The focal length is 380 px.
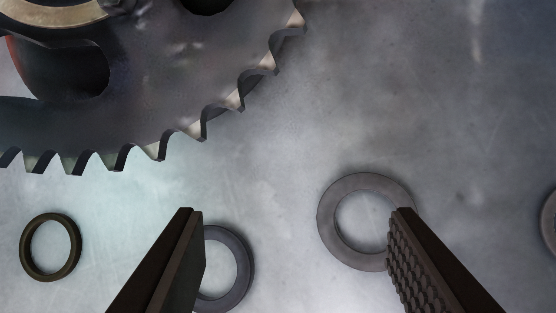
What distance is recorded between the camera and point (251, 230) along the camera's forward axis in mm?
182

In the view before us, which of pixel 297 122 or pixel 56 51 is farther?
pixel 297 122

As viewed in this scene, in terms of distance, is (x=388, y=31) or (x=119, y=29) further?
(x=388, y=31)

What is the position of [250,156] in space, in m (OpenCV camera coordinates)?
(-0.014, 0.000, 0.186)

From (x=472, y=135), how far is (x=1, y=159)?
18.4 cm

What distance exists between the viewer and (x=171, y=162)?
0.195 metres

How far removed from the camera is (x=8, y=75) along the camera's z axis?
22.4 cm

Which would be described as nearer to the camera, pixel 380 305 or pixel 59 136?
pixel 59 136

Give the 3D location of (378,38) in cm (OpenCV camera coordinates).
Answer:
(4.8, -5.6, 18.0)

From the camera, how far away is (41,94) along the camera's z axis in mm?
164

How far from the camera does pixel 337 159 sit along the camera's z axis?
0.177 metres

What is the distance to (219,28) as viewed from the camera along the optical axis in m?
0.120

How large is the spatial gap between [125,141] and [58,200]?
113mm

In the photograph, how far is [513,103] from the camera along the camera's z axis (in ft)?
0.540

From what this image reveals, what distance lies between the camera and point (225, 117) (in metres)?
0.192

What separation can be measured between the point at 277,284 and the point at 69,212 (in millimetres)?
119

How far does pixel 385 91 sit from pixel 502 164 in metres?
0.059
